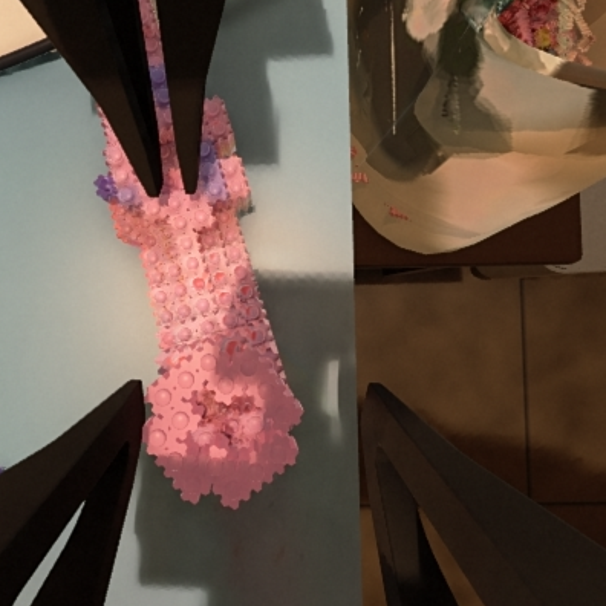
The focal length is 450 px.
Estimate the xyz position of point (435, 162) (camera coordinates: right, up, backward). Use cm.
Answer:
(7.3, 8.0, -26.6)

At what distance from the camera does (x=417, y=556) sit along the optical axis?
0.096 meters

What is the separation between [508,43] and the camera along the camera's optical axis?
0.161 meters

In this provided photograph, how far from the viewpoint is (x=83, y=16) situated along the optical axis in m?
0.088

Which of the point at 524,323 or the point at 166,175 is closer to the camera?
the point at 166,175

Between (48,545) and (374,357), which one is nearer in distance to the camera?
(48,545)

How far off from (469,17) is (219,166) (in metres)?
0.102

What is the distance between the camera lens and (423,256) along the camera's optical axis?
0.444 meters

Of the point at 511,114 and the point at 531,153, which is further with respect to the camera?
the point at 531,153

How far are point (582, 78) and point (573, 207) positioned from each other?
1.088 ft

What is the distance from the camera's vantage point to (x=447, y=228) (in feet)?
1.146

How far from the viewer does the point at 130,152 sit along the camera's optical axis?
0.389 ft

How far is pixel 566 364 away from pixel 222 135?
40.50 inches

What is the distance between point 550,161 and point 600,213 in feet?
1.966

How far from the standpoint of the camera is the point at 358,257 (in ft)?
1.433

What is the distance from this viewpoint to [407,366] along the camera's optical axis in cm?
96.4

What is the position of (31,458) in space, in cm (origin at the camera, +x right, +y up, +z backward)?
(-4.5, -2.6, -7.1)
